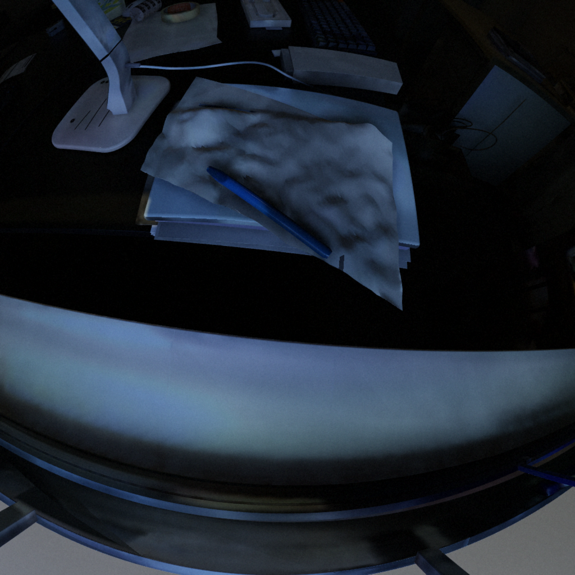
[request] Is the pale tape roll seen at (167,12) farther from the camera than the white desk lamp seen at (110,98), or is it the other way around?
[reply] the pale tape roll
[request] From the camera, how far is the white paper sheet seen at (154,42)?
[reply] 37.4 cm
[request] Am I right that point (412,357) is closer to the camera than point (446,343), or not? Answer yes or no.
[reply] yes
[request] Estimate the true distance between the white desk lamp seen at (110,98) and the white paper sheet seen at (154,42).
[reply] 25.8 cm
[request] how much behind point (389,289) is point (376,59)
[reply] 13.0 cm
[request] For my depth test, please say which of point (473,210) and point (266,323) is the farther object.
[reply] point (473,210)
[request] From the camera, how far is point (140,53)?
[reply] 36.2 cm
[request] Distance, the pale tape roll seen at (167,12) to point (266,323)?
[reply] 102.1 cm
